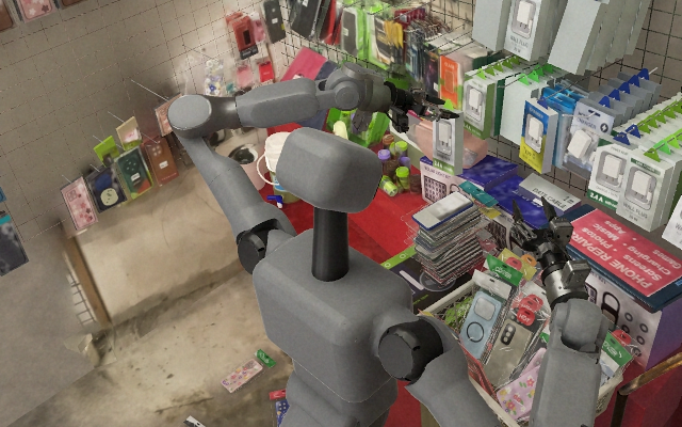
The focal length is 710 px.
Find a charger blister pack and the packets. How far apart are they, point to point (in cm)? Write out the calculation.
Charger blister pack: at (577, 141), depth ≈ 165.7 cm
Packets: at (512, 270), depth ≈ 172.7 cm
Offset in the image plane ≈ 33.6 cm
Depth offset = 172.7 − 165.7 = 7.0 cm
Total distance = √(offset in the image plane² + depth offset²) = √(33.6² + 7.0²) = 34.3 cm
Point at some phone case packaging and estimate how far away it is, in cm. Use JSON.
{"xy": [481, 223], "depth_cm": 188.5}
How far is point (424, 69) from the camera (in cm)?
210.7
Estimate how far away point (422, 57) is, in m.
2.089
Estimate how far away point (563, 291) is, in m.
1.320
